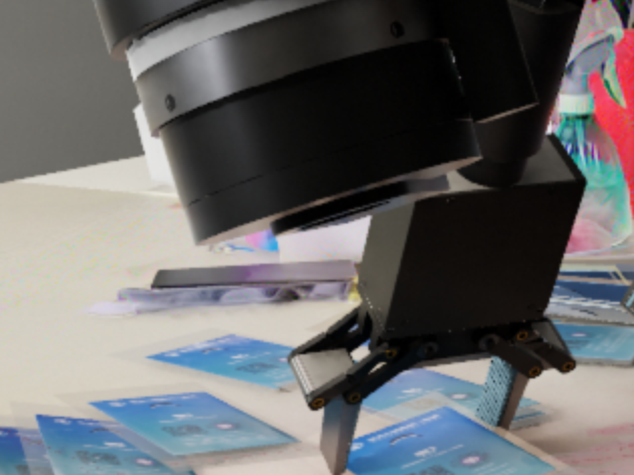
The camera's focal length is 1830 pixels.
Q1. How far does the camera sit from the black phone seen at column 218, row 284?
A1. approximately 144.1 cm

Q2. Estimate the distance that separates the spot at pixel column 192, row 160 and the black phone seen at column 218, row 284.
A2. approximately 101.9 cm

Q3. From the camera, how far is the spot at pixel column 164, row 81?
A3. approximately 42.3 cm

